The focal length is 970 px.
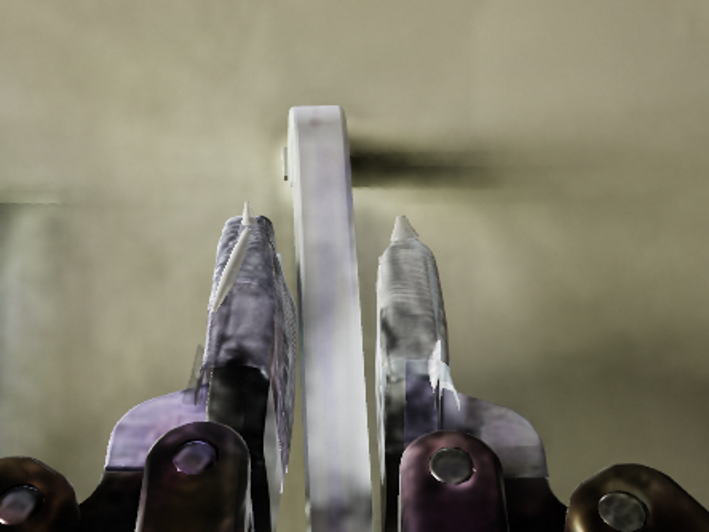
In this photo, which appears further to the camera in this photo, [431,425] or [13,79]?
[13,79]

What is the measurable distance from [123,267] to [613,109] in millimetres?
98

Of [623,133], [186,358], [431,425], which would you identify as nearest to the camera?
[431,425]

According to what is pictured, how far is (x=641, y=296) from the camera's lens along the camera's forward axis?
0.18 metres

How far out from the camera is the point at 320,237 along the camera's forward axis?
143 millimetres

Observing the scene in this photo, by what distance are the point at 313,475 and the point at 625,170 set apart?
9.1cm

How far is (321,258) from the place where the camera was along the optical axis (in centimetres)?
14.1

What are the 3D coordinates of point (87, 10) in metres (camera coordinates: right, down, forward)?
(-0.052, -0.049, 0.188)

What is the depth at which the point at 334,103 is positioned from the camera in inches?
7.27

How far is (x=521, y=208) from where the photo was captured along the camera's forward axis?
0.591 feet

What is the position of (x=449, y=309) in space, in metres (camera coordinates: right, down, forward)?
(0.017, 0.008, 0.173)

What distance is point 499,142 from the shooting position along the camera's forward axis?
18.4 cm

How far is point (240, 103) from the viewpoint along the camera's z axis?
0.18 metres

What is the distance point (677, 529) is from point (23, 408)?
106mm

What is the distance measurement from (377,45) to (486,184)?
0.04 m

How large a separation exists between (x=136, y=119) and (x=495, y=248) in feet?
0.23

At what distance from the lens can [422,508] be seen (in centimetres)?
10.5

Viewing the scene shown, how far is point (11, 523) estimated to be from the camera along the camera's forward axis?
10.3cm

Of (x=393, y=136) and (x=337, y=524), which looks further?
(x=393, y=136)

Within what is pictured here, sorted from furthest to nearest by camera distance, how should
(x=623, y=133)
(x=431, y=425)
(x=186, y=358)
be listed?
(x=623, y=133) → (x=186, y=358) → (x=431, y=425)

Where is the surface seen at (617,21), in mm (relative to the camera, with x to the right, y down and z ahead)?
(53, -49, 196)

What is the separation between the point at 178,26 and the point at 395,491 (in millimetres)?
108
